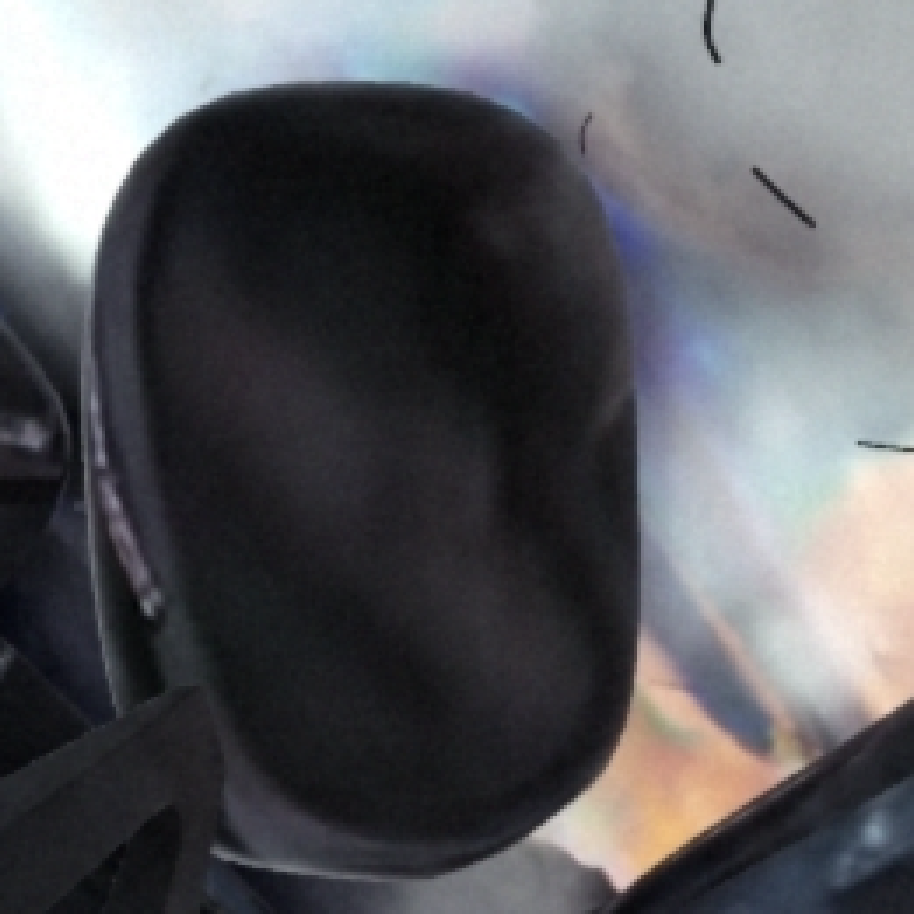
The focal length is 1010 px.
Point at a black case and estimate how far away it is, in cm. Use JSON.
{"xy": [292, 358], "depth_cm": 12.0}
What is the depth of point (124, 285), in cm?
12.0
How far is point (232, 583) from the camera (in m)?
0.129
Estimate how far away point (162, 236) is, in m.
0.118
